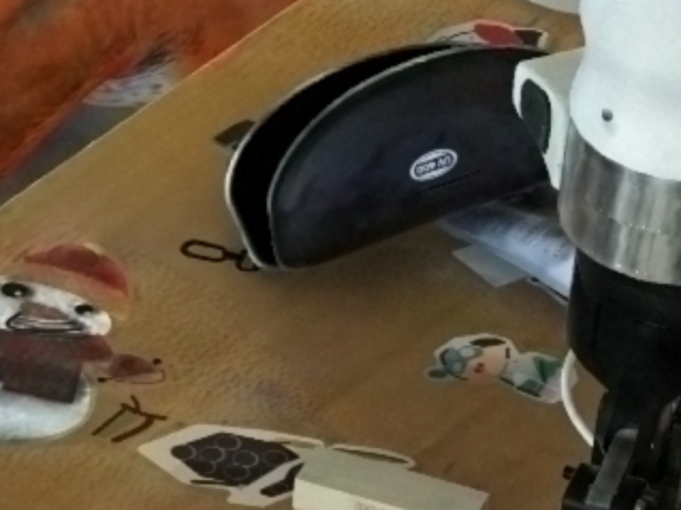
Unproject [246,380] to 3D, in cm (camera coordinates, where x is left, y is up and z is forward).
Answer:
(4.0, -5.3, 246.1)

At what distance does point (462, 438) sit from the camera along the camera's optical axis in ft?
8.00

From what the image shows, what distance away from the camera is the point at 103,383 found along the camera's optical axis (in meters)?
2.45

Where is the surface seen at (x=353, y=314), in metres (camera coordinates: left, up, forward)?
(-0.005, -0.026, 2.505)

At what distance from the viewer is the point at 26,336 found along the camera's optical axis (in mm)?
2476

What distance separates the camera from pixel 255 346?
2.48 m

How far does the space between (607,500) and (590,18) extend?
188 mm

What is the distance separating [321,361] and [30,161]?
1.08m

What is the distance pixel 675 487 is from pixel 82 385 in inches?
14.35

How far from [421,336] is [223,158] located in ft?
0.50

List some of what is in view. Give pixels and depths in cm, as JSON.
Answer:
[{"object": "black spectacle case", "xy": [357, 156], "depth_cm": 248.2}, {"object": "wooden block", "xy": [334, 481], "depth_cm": 233.6}]

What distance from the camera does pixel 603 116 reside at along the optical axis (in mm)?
2076

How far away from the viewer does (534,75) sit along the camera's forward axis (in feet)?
7.07

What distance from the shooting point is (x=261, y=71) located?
2.65m

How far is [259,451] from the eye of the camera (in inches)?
95.35
